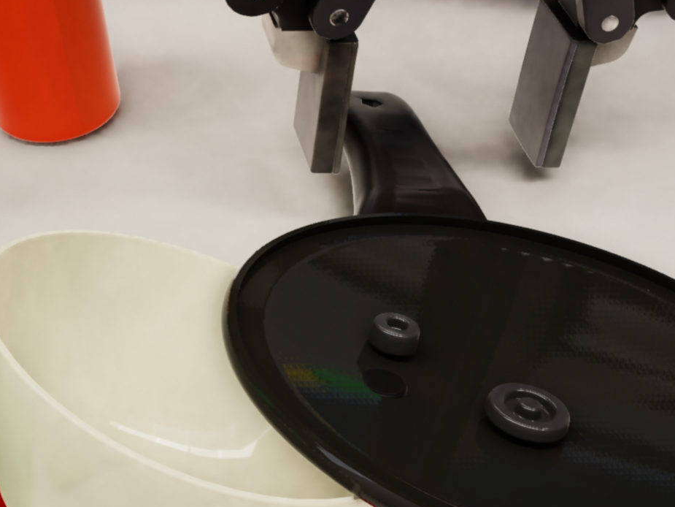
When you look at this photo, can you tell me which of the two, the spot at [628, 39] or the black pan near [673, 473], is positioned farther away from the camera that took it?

spot at [628, 39]

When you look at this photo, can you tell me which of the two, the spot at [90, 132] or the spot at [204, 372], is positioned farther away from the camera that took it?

spot at [90, 132]

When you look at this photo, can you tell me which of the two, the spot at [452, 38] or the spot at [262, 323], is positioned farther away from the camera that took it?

spot at [452, 38]

